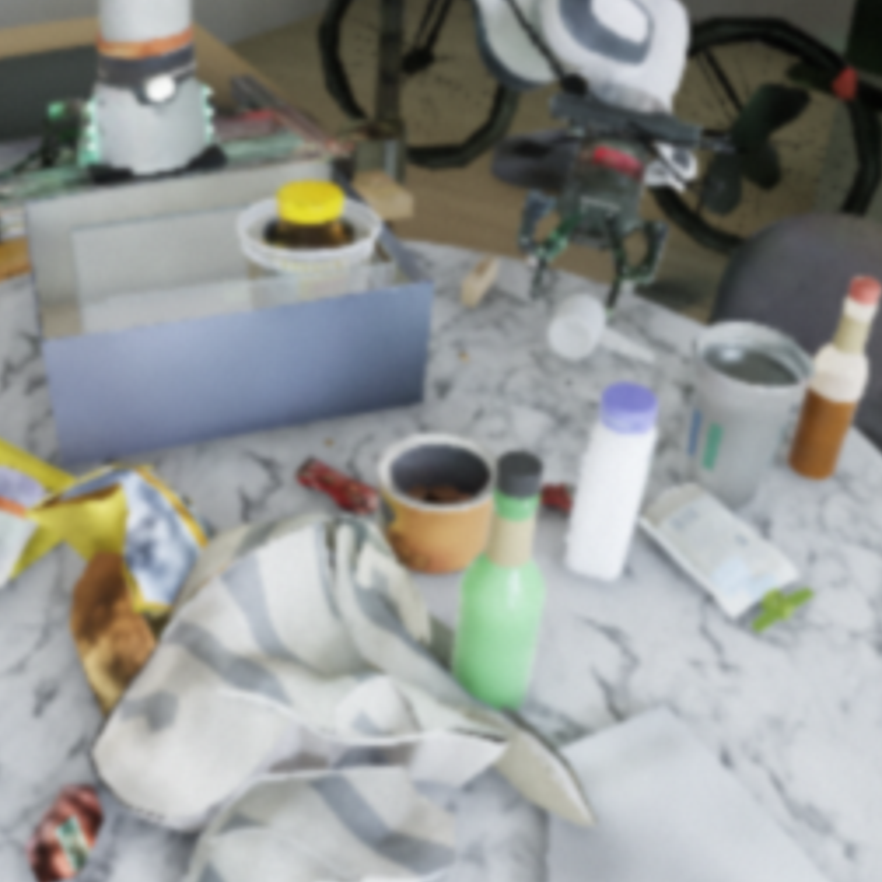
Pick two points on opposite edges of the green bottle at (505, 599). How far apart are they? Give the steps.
Actual size ~ 4.7 cm
Edges: (458, 592), (542, 606)
Apparent size = sqrt((542 - 458)**2 + (606 - 592)**2) = 85 px
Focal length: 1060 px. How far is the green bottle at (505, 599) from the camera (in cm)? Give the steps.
Depth = focal length * actual size / apparent size = 1060 * 4.7 / 85 = 58.6 cm
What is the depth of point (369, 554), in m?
0.658
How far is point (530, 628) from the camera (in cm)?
58.3
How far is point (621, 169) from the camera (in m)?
0.977
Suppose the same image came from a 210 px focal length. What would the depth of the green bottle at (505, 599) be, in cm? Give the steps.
Depth = focal length * actual size / apparent size = 210 * 4.7 / 85 = 11.6 cm
